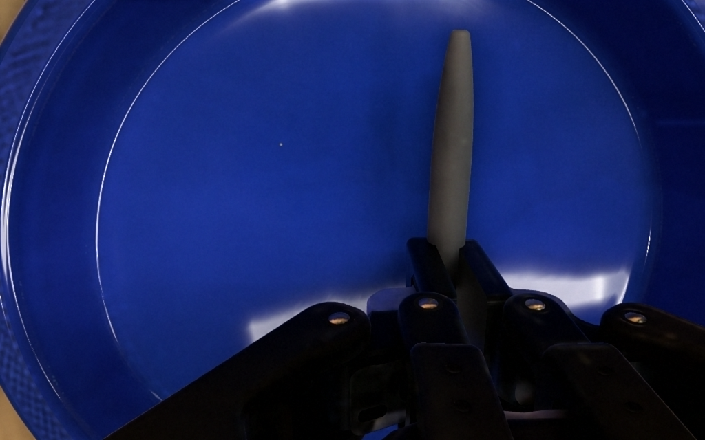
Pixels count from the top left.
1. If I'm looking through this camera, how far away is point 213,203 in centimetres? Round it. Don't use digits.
eighteen centimetres
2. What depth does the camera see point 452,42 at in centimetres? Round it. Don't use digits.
fourteen centimetres
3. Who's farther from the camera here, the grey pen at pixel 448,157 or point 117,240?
point 117,240
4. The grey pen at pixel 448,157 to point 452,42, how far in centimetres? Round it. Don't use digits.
three centimetres
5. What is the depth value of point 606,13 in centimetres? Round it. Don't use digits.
sixteen centimetres
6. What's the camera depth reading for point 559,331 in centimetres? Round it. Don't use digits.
twelve centimetres
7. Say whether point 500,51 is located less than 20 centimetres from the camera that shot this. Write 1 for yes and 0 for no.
1
